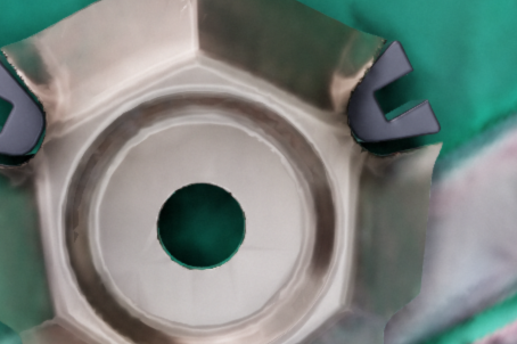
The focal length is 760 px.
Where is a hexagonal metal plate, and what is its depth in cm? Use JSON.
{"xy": [190, 115], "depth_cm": 12.8}
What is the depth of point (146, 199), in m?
0.131
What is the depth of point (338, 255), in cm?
13.1
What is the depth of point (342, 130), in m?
0.126
